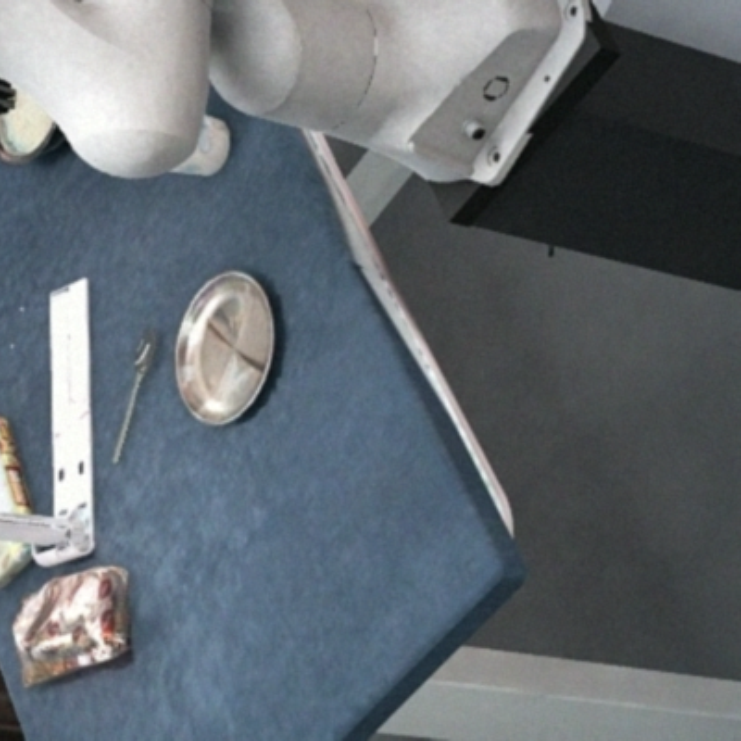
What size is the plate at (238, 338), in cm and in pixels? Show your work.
True size ≈ 13.9 cm
Edge pixels: (200, 421), (249, 274)
Size in pixels = sqrt((249 - 200)^2 + (421 - 274)^2) = 155 px
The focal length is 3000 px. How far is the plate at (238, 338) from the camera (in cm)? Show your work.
Distance = focal length * true size / size in pixels = 3000 * 13.9 / 155 = 269.0 cm
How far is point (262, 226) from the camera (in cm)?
267.4
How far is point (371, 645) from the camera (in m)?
2.474
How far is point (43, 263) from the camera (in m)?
2.941
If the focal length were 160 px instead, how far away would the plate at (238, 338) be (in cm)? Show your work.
Distance = focal length * true size / size in pixels = 160 * 13.9 / 155 = 14.3 cm
